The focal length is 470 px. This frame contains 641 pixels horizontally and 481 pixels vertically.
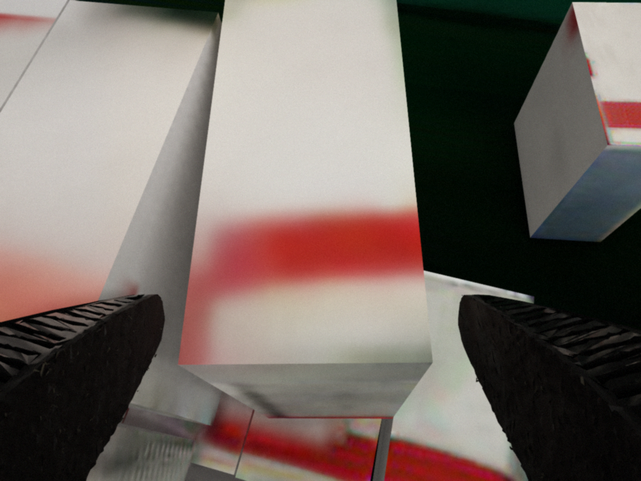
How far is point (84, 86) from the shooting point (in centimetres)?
15.7

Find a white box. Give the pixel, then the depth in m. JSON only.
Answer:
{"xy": [289, 82], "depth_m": 0.150}

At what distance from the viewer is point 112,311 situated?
9.4 centimetres

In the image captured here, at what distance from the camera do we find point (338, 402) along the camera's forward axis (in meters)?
0.176

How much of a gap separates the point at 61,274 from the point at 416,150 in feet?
1.274

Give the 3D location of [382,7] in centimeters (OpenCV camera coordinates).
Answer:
(2.1, -8.0, 16.2)

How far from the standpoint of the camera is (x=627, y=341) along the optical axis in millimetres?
79

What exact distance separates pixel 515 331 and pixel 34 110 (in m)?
0.157

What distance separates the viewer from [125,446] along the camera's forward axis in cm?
16.0

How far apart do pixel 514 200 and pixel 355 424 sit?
0.289 metres

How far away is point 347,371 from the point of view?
120 mm

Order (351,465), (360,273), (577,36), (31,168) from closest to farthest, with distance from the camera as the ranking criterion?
1. (360,273)
2. (31,168)
3. (351,465)
4. (577,36)

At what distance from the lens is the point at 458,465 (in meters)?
0.216

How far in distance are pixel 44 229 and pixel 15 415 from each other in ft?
0.272

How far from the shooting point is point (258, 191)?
133 mm

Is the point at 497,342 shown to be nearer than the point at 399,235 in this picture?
Yes

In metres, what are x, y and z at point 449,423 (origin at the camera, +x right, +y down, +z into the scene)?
(0.061, 0.087, 0.224)
